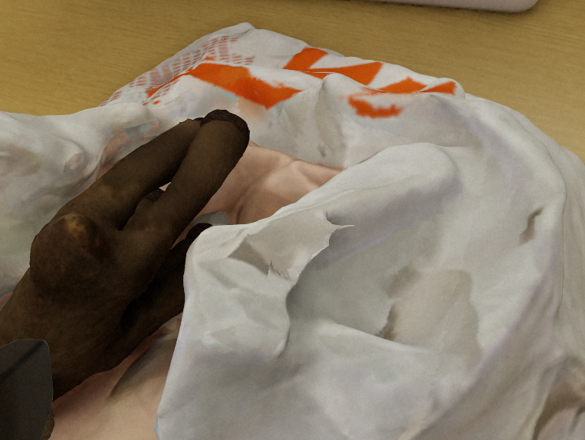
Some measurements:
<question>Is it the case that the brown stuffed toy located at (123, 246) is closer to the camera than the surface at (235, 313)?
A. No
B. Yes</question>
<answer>A. No</answer>
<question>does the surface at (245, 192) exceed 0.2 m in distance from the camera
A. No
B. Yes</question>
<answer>B. Yes</answer>
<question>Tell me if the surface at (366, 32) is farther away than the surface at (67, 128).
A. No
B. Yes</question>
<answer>B. Yes</answer>
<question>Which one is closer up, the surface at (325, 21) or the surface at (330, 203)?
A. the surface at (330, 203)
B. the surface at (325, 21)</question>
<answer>A. the surface at (330, 203)</answer>
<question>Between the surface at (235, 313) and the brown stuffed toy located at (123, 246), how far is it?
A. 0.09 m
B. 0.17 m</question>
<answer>A. 0.09 m</answer>
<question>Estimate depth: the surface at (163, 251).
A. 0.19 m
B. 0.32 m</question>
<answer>B. 0.32 m</answer>
